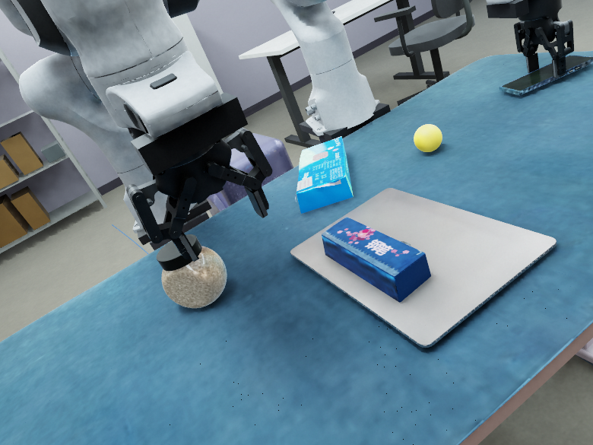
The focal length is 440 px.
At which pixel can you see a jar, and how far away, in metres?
(190, 281), 0.636 metres

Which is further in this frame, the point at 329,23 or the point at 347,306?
the point at 329,23

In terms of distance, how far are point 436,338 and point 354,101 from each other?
730 millimetres

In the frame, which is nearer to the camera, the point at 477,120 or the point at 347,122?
the point at 477,120

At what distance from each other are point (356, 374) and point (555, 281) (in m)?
0.234

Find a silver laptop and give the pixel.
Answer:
[470, 260]

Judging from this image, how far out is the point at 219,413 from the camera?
48.5 centimetres

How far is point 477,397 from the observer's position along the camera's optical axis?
1.270ft

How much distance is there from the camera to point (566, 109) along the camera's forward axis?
76.5cm

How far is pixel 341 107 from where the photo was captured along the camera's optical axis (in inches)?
41.39

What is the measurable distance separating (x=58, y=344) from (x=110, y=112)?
1.729 ft

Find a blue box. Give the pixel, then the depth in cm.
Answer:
[361, 252], 54.8 cm

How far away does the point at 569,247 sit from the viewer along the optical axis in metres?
0.494

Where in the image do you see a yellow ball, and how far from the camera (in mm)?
(430, 141), 795 mm

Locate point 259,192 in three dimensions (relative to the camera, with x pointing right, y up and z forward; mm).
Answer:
(-41, 33, 496)

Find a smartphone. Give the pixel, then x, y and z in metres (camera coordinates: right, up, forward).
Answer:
(530,81), at (0.473, 0.284, 0.886)

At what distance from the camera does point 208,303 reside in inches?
26.00

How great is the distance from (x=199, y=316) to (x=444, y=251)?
1.192 feet

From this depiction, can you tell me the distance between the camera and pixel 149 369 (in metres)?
0.597

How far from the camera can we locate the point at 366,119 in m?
1.065

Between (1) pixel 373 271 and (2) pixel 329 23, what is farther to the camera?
(2) pixel 329 23

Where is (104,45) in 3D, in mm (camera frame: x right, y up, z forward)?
(-146, 135, 341)
